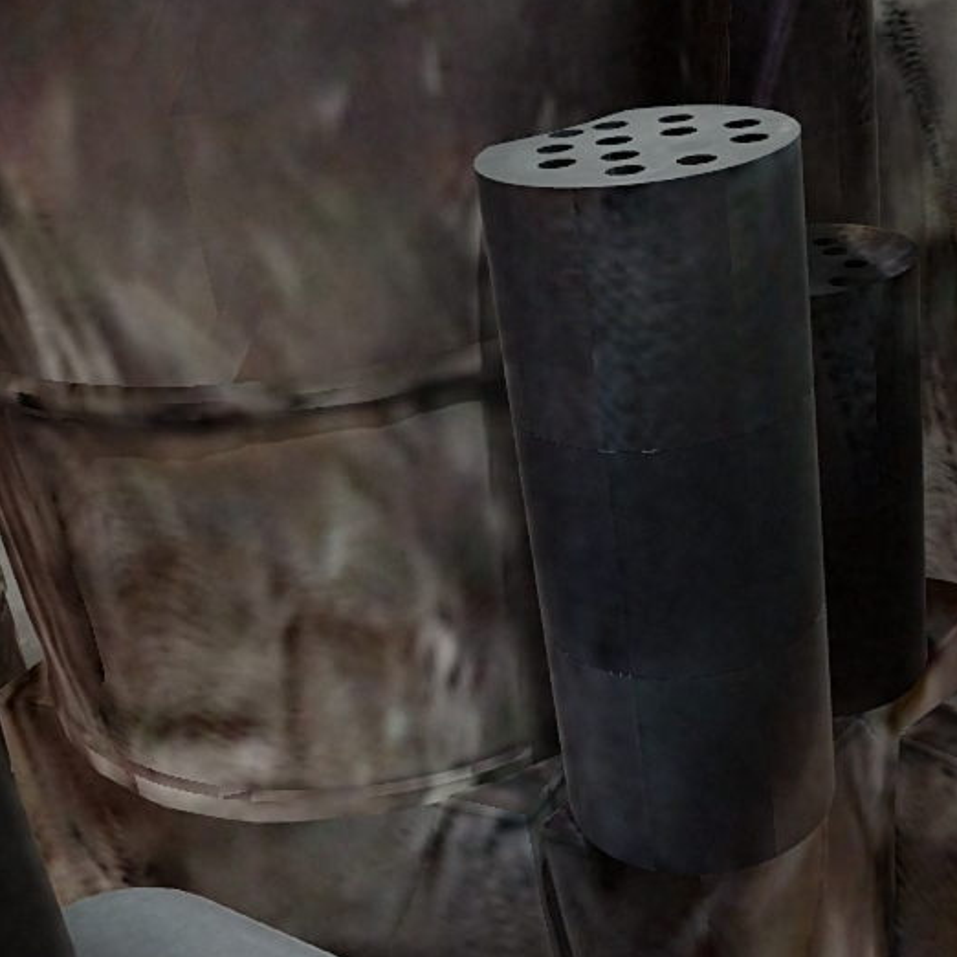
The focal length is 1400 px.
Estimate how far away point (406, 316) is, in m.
0.505
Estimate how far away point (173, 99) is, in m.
0.464
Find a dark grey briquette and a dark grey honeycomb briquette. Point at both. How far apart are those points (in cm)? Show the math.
Dark grey briquette: pixel (774, 781), depth ≈ 52.3 cm
Dark grey honeycomb briquette: pixel (662, 323), depth ≈ 44.1 cm
Gap in the image plane ≈ 17.1 cm
Depth gap = 52.3 - 44.1 = 8.2 cm
Distance = √(gap in the image plane² + depth gap²) = √(17.1² + 8.2²) = 19.0 cm
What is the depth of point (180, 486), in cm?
52.7
